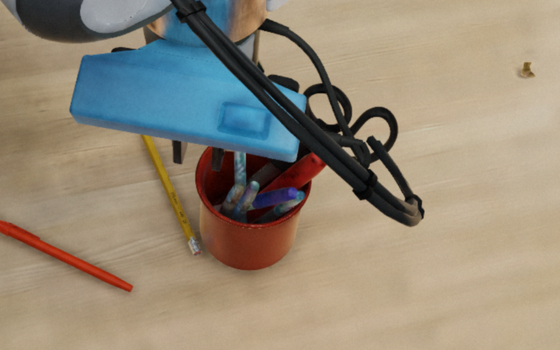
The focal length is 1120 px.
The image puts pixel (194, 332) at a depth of 87 cm.
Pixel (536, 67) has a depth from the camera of 104 cm.
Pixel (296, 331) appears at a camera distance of 88 cm.
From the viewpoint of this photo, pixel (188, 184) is 94 cm away.
